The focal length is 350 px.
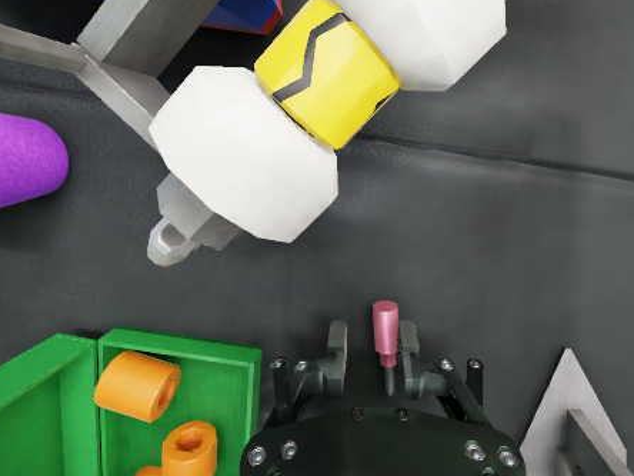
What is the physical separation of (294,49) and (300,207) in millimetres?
36

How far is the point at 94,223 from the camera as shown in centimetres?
23.0

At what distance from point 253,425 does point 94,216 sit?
0.161 meters

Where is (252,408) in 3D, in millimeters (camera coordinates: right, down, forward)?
(-36, 99, 225)

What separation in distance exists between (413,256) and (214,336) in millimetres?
135

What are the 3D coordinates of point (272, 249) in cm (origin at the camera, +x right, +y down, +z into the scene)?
(-2.4, 0.5, 21.3)

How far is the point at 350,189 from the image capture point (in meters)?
0.194

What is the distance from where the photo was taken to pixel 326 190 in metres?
0.087

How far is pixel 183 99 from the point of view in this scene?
0.077 meters

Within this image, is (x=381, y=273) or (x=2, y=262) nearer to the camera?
(x=381, y=273)

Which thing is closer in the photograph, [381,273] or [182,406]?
[381,273]

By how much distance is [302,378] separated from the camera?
0.158 meters

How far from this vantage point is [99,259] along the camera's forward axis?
237 millimetres

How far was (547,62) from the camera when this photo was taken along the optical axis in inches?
6.14

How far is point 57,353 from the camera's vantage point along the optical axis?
218 mm

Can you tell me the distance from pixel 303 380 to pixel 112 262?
15.1cm
